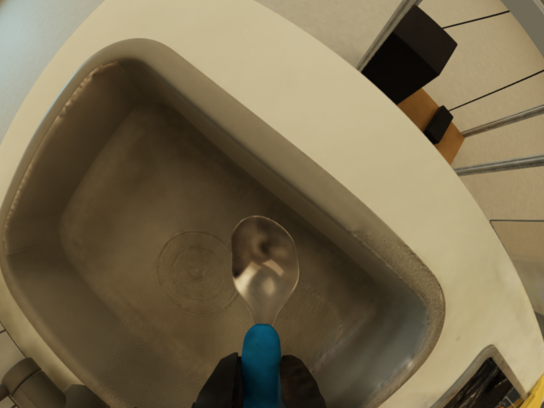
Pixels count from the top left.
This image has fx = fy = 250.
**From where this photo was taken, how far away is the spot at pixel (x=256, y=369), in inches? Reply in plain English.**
I'd estimate 3.9 in.

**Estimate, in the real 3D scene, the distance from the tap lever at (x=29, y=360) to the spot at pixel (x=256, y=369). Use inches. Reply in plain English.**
Estimated: 5.3 in.

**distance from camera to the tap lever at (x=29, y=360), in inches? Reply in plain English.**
It's roughly 2.9 in from the lens.

